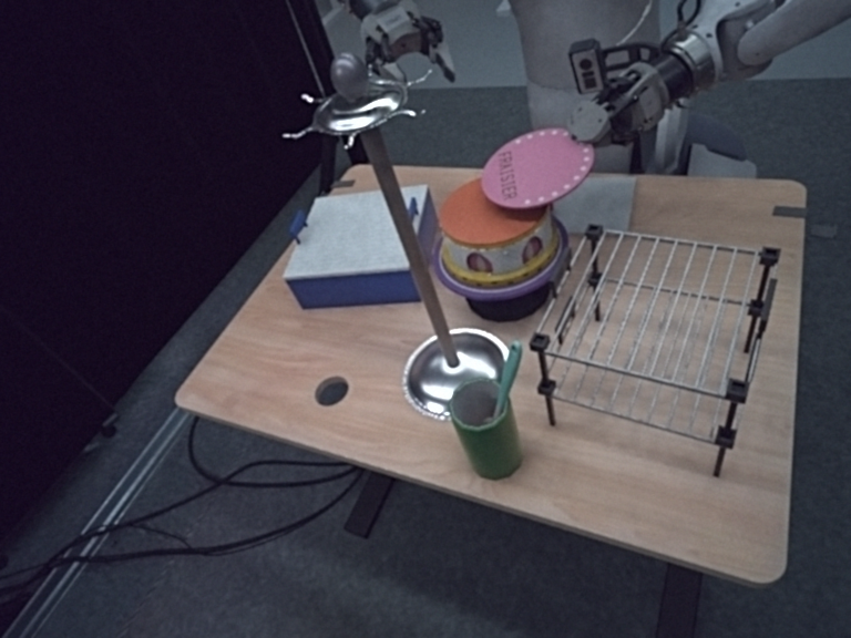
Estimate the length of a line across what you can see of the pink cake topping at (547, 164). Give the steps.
Real span ≈ 13.8 cm
Edges: (482, 187), (592, 150)
Span in pixels = √((592 − 482)² + (187 − 150)²) = 116 px
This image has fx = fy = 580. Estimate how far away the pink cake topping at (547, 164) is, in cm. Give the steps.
Distance = focal length × real span / span in pixels = 580 × 13.8 / 116 = 69.0 cm
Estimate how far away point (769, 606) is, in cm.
101.9
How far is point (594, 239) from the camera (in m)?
0.65
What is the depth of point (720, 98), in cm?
207.5
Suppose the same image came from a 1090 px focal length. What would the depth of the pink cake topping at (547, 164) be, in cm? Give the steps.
Distance = focal length × real span / span in pixels = 1090 × 13.8 / 116 = 129.7 cm
